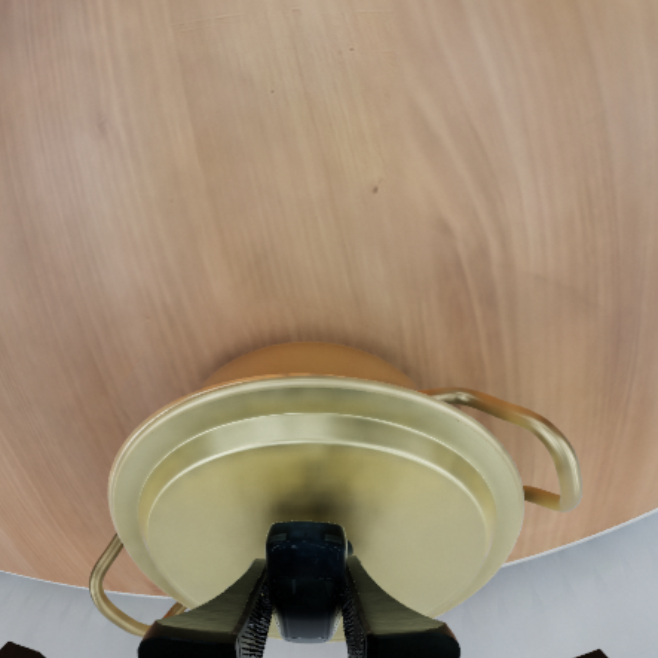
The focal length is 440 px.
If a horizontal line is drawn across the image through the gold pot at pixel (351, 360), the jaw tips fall below it.
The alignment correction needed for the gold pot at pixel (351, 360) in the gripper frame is 1.8 cm to the right and 8.7 cm up.
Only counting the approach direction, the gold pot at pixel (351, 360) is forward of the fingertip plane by 2.9 cm.
